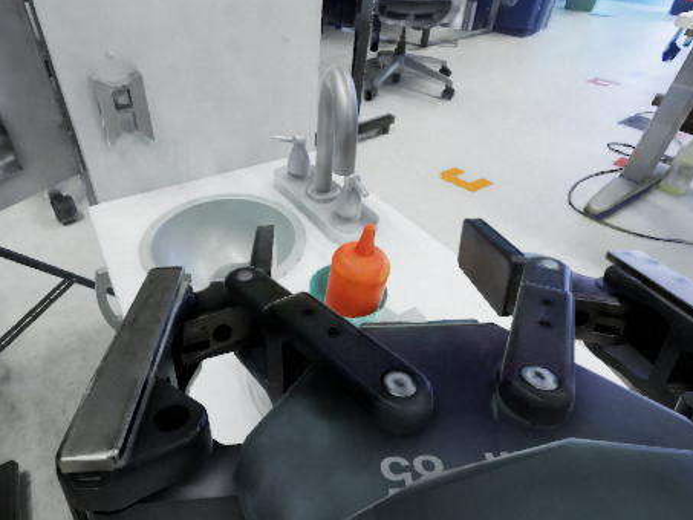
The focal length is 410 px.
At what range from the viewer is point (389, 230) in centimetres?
44.3

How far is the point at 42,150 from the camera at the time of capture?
551 millimetres

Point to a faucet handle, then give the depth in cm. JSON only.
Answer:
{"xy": [302, 162], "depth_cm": 46.3}

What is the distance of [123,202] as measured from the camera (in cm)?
43.6

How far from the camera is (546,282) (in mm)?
118

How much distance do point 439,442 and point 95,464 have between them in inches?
2.15

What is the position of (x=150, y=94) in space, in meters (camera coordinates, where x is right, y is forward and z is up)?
(-0.206, 0.395, 0.174)

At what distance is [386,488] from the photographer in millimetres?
66

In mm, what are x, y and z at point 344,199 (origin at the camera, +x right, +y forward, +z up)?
(-3, 405, 62)

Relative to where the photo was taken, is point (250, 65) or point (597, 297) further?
point (250, 65)

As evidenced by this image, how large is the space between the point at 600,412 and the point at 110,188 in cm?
47.8

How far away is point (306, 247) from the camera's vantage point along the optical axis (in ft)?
1.340

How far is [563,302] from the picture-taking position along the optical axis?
4.02 inches

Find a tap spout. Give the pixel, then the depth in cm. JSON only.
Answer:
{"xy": [331, 106], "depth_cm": 38.3}

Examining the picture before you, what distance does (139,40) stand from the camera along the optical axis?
1.183 ft

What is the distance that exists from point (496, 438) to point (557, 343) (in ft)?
0.084

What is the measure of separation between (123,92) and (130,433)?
1.350 feet

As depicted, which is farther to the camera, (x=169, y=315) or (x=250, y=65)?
(x=250, y=65)

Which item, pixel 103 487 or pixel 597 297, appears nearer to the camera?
pixel 103 487
